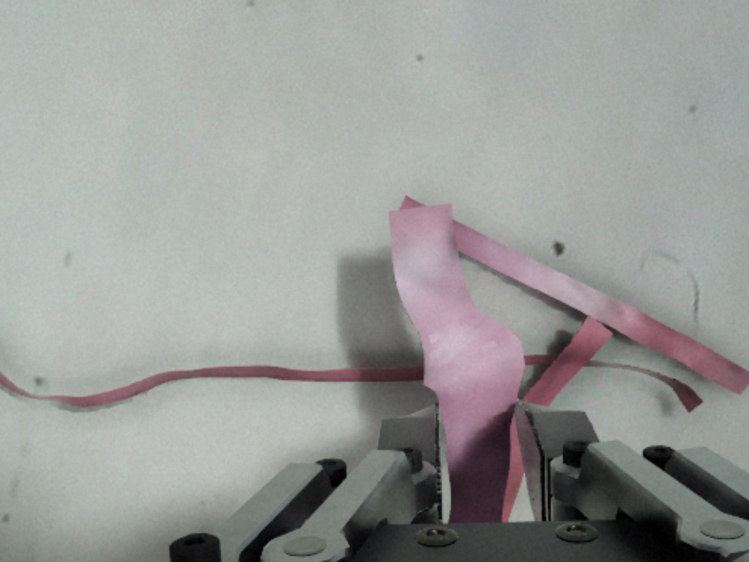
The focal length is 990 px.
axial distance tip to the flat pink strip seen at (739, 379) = 3.8 cm
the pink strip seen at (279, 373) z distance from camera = 27.3 cm
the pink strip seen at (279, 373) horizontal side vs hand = left
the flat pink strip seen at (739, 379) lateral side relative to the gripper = right
